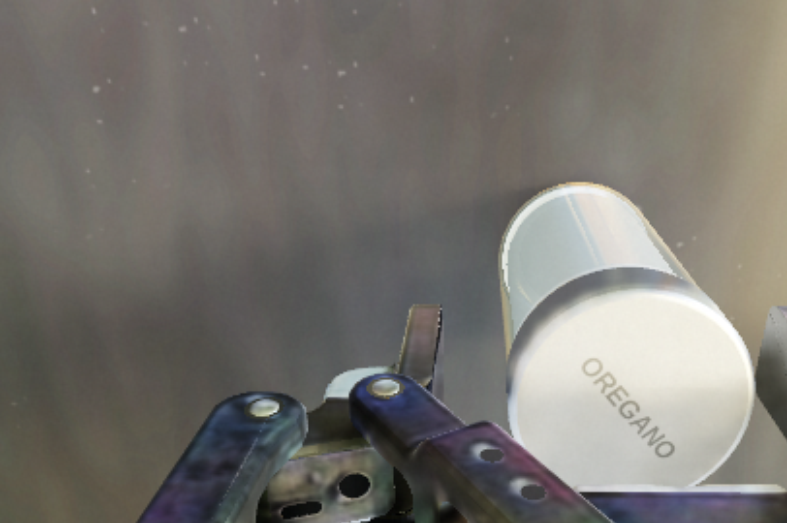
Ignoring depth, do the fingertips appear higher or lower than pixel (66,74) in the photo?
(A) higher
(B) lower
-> (B) lower
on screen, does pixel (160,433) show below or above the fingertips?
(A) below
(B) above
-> (A) below
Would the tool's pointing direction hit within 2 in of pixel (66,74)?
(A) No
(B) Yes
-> (A) No
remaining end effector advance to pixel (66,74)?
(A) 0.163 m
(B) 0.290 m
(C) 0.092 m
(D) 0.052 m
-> (D) 0.052 m
